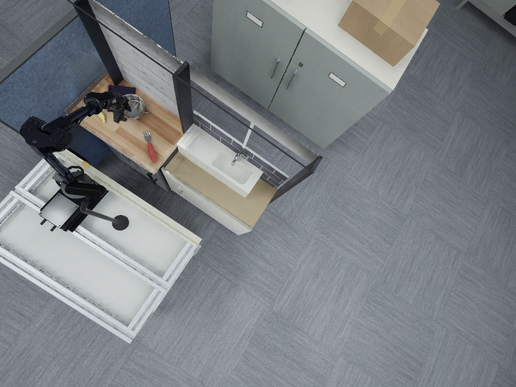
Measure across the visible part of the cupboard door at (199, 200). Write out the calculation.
Actual span ~ 47.1 cm
Endpoints: (164, 176), (245, 232)
Apparent span = sqrt((245 - 164)**2 + (232 - 176)**2) = 98 px
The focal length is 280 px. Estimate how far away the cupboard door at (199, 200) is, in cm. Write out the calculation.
Distance = focal length * actual span / apparent span = 280 * 47.1 / 98 = 134.6 cm
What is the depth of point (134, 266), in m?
1.04
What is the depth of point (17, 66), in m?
0.83
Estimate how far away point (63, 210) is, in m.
0.96
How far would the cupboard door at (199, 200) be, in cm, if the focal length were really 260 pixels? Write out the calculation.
Distance = focal length * actual span / apparent span = 260 * 47.1 / 98 = 125.0 cm
